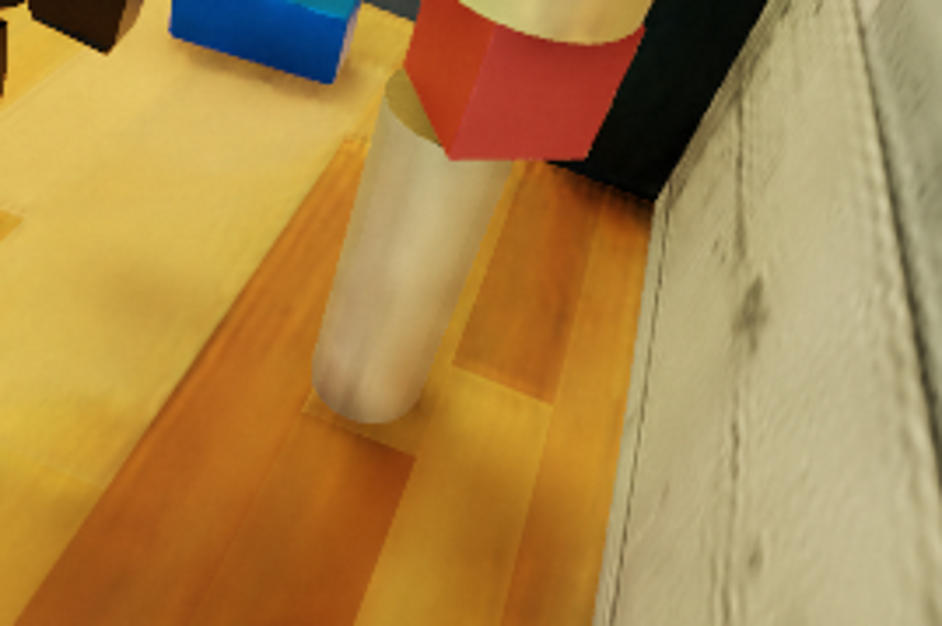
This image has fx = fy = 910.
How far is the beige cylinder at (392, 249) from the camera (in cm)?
19.5
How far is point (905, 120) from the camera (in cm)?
14.4
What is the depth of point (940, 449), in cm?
10.0
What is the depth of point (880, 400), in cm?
11.7
